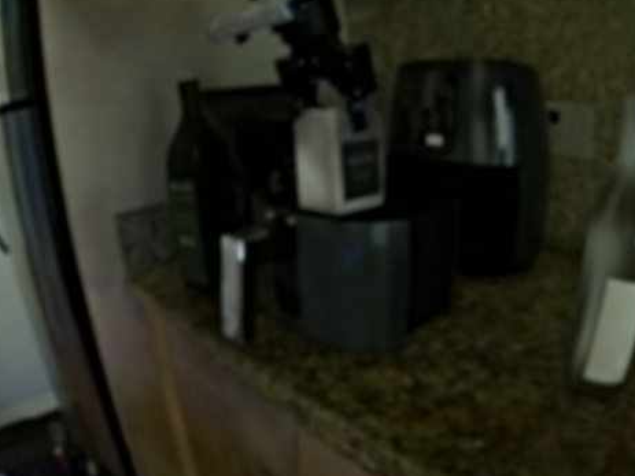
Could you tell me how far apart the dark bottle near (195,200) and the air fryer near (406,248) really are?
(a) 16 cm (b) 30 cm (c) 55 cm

b

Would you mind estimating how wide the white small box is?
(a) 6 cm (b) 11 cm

b

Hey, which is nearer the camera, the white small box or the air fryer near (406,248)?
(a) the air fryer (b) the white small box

a

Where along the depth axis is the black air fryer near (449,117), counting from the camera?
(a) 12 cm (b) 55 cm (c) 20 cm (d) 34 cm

b

